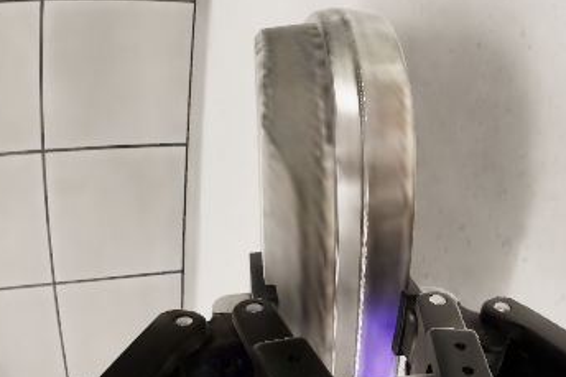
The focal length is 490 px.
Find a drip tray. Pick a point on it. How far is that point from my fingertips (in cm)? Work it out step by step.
Where the fingertips would meet: at (318, 274), depth ≈ 17.4 cm
Drip tray: at (339, 132), depth ≈ 12.6 cm
Ahead = object depth - fingertip depth = 12.6 - 17.4 = -4.8 cm
Right of the fingertips ≈ -0.2 cm
Down from the fingertips ≈ -4.0 cm
Straight-line distance = sqrt(ahead^2 + right^2 + down^2) = sqrt((-4.8)^2 + (-0.2)^2 + (-4.0)^2) = 6.3 cm
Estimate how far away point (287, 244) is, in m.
0.14
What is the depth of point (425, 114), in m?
0.23
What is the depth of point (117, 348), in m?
0.78
